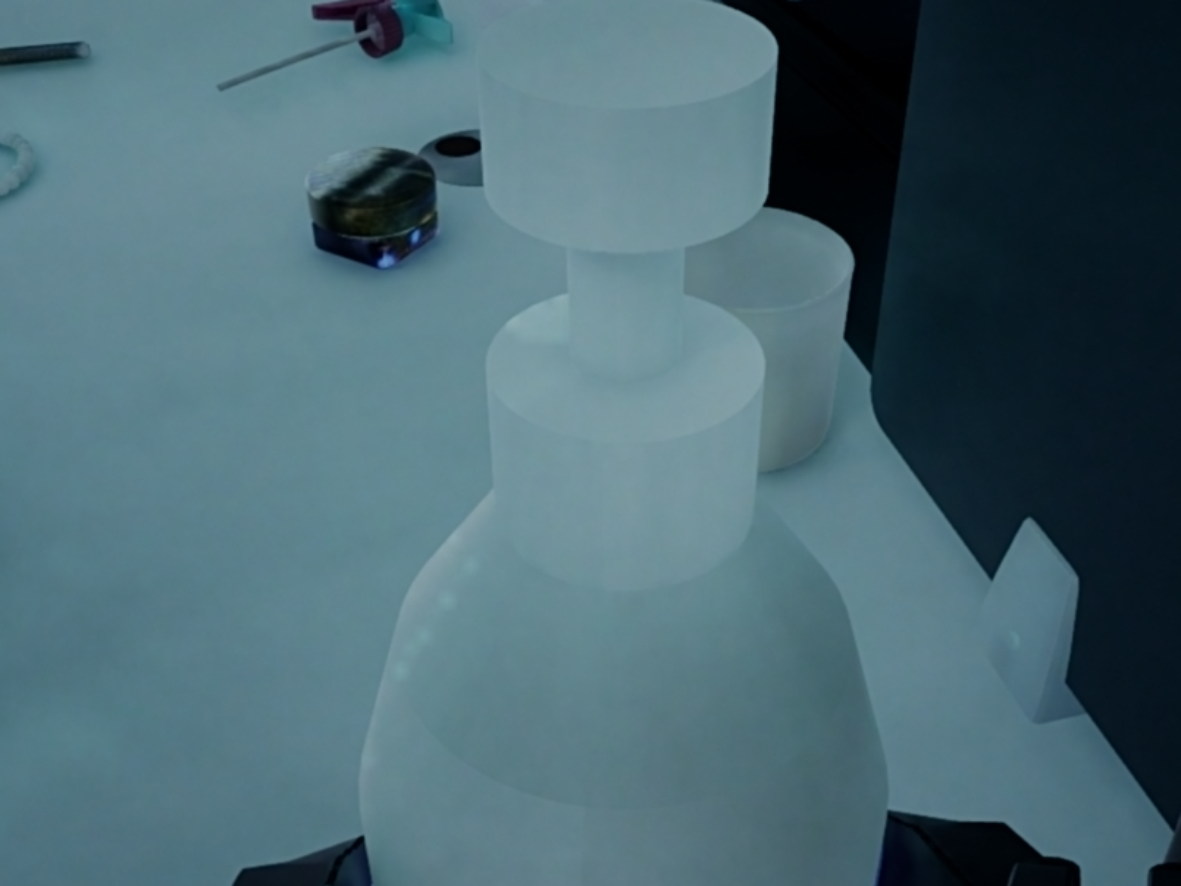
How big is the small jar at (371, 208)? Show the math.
Real size ≈ 6.1 cm
Opposite edges: (308, 211), (437, 205)
Size in pixels = sqrt((437 - 308)^2 + (211 - 205)^2) = 129 px
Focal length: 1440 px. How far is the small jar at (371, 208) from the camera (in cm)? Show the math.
Distance = focal length * real size / size in pixels = 1440 * 6.1 / 129 = 68.1 cm
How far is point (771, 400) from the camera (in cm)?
54.2
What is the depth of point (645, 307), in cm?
14.5
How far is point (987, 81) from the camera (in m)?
0.439
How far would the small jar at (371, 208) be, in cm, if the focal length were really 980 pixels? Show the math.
Distance = focal length * real size / size in pixels = 980 * 6.1 / 129 = 46.3 cm
